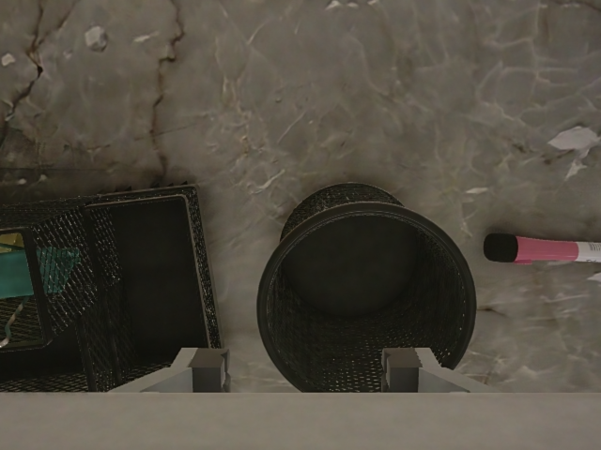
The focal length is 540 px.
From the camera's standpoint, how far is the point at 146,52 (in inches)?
11.46

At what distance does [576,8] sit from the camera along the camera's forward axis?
0.283 metres

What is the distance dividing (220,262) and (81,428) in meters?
0.210

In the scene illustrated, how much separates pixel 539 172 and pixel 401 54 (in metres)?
0.103

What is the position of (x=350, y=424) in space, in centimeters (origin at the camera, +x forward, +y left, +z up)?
(10.5, -1.0, -3.9)

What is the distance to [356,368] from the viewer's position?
0.253 m

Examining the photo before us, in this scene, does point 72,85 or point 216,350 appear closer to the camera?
point 216,350

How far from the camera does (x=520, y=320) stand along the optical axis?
0.318 meters

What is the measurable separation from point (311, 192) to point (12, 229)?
0.497 ft

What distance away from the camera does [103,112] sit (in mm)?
298

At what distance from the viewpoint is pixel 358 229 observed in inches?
12.07

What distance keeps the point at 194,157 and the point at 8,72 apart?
10.9 cm

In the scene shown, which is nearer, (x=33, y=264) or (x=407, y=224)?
(x=33, y=264)

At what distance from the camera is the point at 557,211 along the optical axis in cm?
30.5

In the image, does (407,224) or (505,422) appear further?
(407,224)

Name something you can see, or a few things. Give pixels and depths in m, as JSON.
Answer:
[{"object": "black mesh pen cup", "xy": [357, 253], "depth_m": 0.309}]

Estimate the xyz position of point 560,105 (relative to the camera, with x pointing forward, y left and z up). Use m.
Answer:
(0.293, -0.143, 0.066)

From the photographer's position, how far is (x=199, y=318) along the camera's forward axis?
31.8cm
